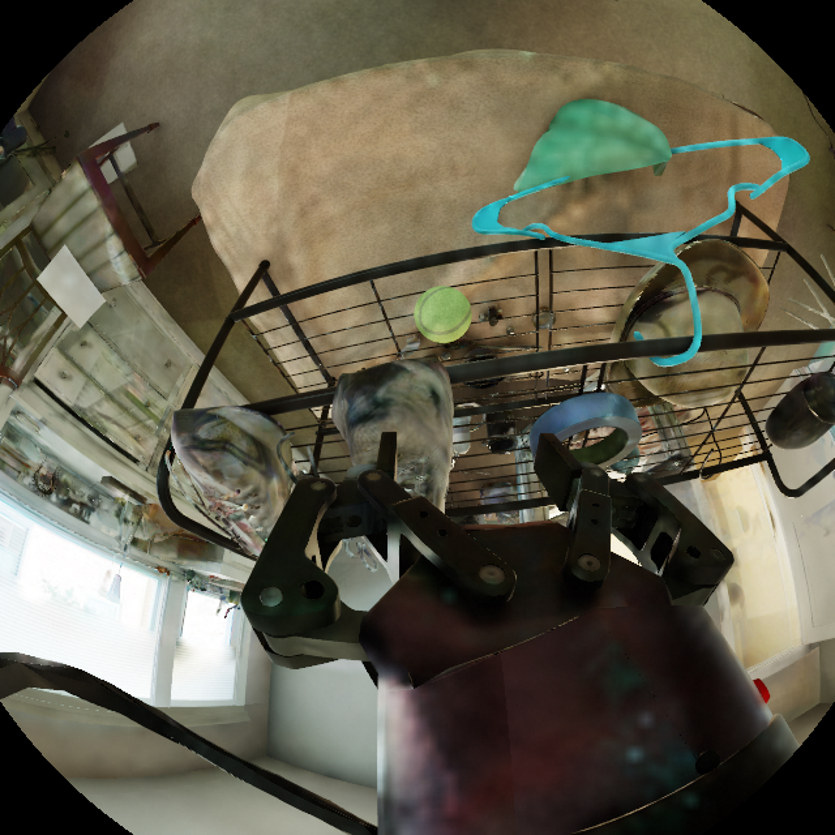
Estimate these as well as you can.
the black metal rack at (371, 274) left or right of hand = left
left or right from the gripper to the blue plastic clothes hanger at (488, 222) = right
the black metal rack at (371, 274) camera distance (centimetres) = 36.1
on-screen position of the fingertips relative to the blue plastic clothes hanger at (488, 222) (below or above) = below
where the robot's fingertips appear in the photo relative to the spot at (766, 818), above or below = above
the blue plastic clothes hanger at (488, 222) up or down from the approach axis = up
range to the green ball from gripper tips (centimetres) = 21.5
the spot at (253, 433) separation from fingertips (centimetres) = 18.1
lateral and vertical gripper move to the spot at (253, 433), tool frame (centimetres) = 15.3 left; 3.3 down
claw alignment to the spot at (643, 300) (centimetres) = 27.4 right; 8.0 up
